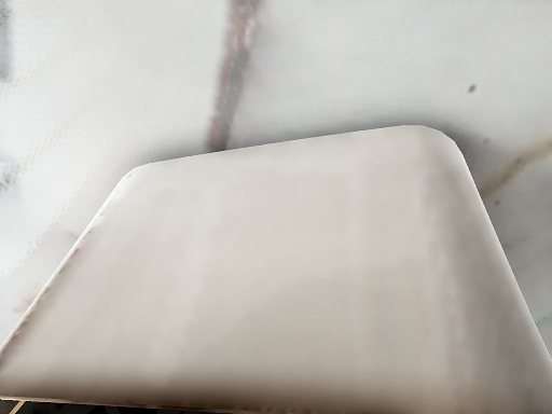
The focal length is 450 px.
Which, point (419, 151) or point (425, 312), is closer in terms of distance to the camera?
point (425, 312)

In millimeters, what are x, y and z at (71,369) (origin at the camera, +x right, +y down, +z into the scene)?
(-35, 28, 76)

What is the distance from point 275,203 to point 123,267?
36 millimetres

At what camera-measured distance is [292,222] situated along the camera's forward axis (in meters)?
0.097

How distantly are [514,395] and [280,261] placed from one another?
1.73 inches

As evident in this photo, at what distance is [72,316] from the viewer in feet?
0.285

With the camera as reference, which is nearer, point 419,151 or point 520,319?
point 520,319

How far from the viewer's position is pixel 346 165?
0.366ft

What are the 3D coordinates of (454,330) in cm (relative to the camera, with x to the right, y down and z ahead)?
(2.8, 1.9, 7.0)

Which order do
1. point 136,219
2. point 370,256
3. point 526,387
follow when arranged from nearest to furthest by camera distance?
point 526,387 < point 370,256 < point 136,219

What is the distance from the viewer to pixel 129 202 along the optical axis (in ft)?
0.384

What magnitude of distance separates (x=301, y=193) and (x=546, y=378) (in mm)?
59

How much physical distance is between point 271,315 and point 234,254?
1.9cm

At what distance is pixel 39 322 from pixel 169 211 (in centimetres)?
3.7

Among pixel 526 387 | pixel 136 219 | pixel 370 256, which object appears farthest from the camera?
pixel 136 219

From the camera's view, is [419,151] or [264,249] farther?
[419,151]

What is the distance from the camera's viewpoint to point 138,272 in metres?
0.093

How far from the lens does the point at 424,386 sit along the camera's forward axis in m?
0.063

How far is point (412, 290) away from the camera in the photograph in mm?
77

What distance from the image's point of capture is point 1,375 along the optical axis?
0.258 ft

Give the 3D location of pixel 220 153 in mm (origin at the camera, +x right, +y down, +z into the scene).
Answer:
(-16, -15, 129)

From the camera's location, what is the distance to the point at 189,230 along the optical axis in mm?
102
